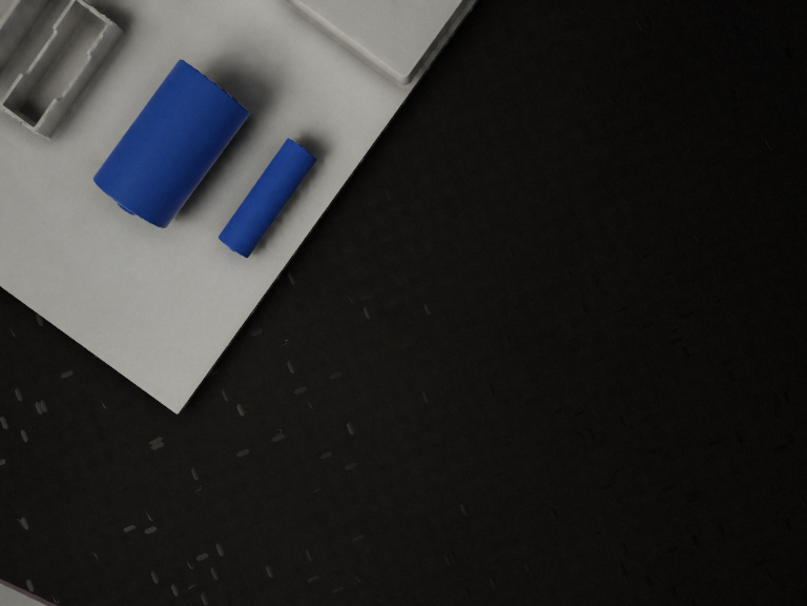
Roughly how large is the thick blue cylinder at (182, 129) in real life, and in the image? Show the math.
Physical span ≈ 5.8 cm
Opposite edges: (123, 210), (216, 84)
Span in pixels = √((216 − 123)² + (210 − 84)²) = 157 px
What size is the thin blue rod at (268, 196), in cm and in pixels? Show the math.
Physical span ≈ 5.0 cm
Opposite edges: (231, 250), (303, 147)
Span in pixels = √((303 − 231)² + (250 − 147)²) = 126 px
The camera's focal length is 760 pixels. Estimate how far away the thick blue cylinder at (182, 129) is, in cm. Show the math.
Depth = focal length × physical span ÷ span in pixels = 760 × 5.8 ÷ 157 = 28.1 cm
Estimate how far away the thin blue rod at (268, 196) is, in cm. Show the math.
Depth = focal length × physical span ÷ span in pixels = 760 × 5.0 ÷ 126 = 30.2 cm
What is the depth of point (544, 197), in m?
0.323
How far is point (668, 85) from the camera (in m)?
0.321
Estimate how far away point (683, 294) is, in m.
0.324
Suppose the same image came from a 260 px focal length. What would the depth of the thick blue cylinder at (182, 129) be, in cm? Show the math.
Depth = focal length × physical span ÷ span in pixels = 260 × 5.8 ÷ 157 = 9.6 cm
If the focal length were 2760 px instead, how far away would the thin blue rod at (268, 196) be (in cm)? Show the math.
Depth = focal length × physical span ÷ span in pixels = 2760 × 5.0 ÷ 126 = 109.5 cm
